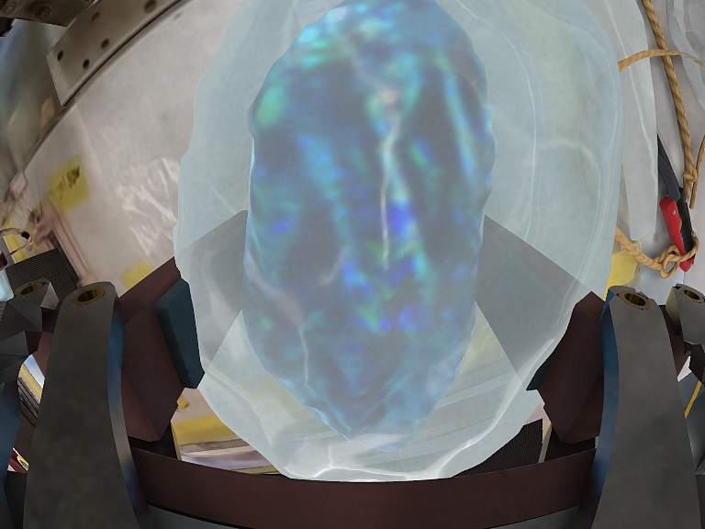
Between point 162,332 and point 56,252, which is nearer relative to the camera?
point 162,332

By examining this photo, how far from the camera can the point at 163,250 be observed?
0.140 metres

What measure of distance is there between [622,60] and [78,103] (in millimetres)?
260

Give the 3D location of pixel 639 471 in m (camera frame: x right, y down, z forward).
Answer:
(0.021, 0.015, 0.014)

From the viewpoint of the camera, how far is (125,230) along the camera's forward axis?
0.137 metres

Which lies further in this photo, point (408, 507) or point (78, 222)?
point (78, 222)

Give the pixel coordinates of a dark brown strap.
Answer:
(536, 448)

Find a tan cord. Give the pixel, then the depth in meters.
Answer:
(689, 167), 0.114 meters

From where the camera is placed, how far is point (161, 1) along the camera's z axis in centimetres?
9.2

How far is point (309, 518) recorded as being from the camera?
19 millimetres

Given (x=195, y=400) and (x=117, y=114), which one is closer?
(x=117, y=114)

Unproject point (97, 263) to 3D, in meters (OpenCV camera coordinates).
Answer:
(-0.141, -0.001, 0.144)

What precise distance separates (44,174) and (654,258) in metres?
0.361

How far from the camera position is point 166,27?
0.099m

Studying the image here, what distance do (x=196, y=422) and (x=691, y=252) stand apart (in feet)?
1.123

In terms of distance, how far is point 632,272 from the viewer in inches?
5.44

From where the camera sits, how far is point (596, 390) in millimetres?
38

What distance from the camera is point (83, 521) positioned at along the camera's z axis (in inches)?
0.44

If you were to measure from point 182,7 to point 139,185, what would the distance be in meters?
0.084
